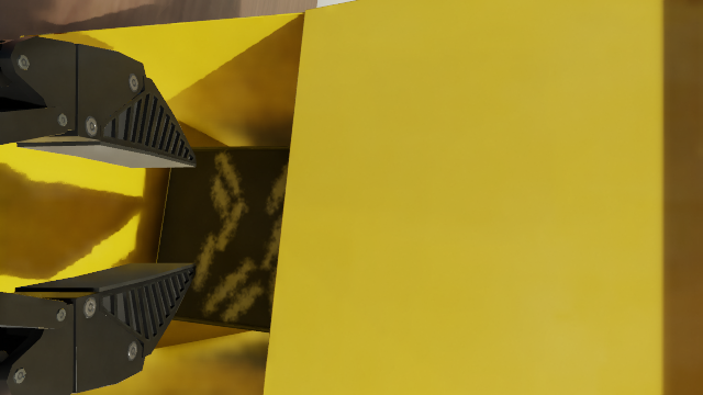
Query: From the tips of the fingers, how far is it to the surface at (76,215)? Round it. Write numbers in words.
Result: Six centimetres
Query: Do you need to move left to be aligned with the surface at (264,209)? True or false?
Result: False
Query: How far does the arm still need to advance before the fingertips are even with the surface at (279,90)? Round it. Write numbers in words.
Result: Three centimetres
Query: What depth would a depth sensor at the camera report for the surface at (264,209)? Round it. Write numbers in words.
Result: Twenty-six centimetres
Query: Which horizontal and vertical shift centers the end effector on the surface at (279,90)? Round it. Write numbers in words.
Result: Right by four centimetres, then up by six centimetres
